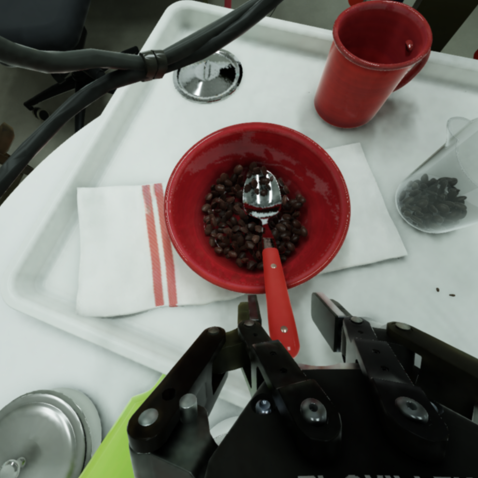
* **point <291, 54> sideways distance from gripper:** right: 4.2cm
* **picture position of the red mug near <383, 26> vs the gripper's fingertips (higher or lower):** higher
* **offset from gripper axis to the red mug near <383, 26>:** right: 12.1cm, up: 26.0cm
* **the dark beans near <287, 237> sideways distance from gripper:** right: 1.5cm
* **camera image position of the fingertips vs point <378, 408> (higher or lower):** higher
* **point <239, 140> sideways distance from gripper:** left: 3.2cm
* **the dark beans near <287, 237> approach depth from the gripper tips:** 6.7cm
